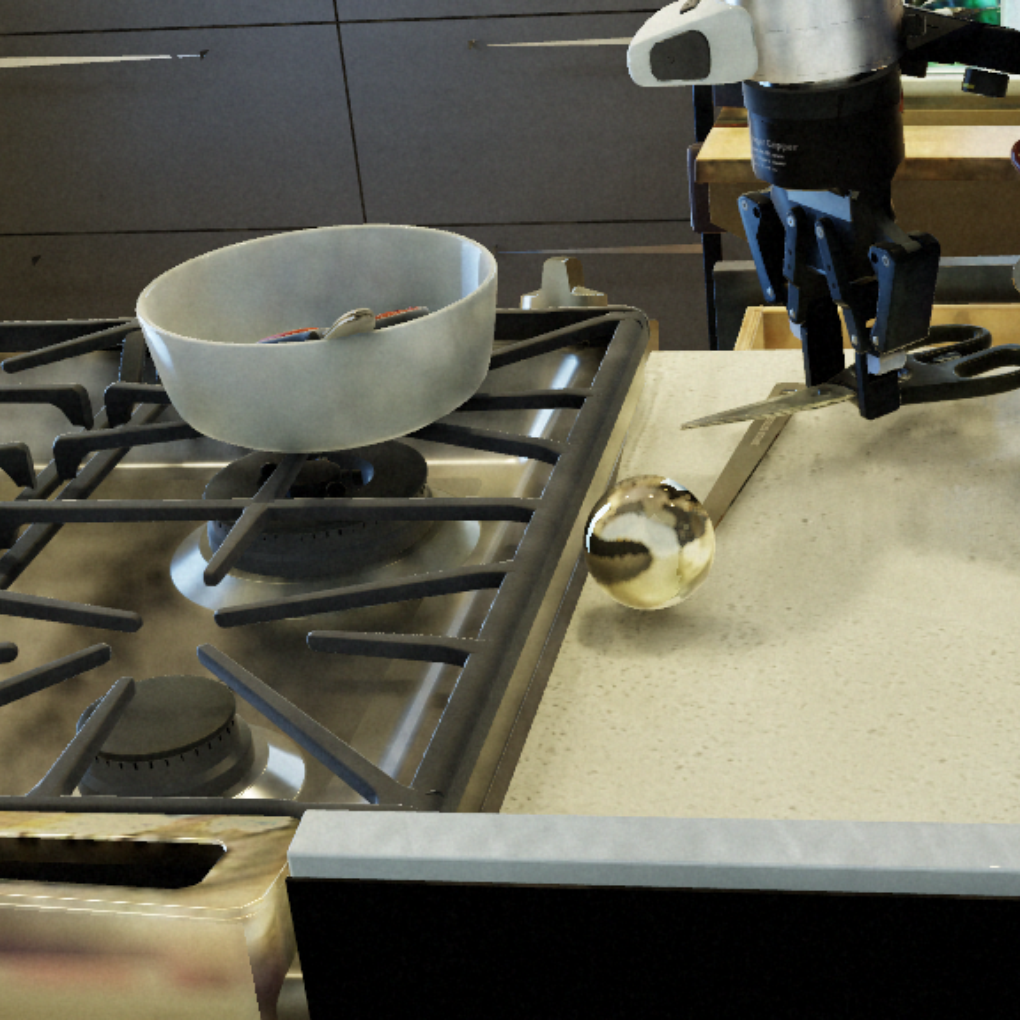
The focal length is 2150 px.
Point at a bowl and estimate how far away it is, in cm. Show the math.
Pixel: (429, 372)
Edges: (154, 363), (495, 315)
Size in the image = sqrt((495 - 154)^2 + (363 - 315)^2) = 344 px
Actual size: about 16.4 cm
Distance = focal length * actual size / size in the image = 2150 * 16.4 / 344 = 102.5 cm
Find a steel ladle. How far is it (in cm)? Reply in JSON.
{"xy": [633, 526], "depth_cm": 92.7}
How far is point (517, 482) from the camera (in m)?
1.16
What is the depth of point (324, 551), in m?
1.06
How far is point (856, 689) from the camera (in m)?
0.89
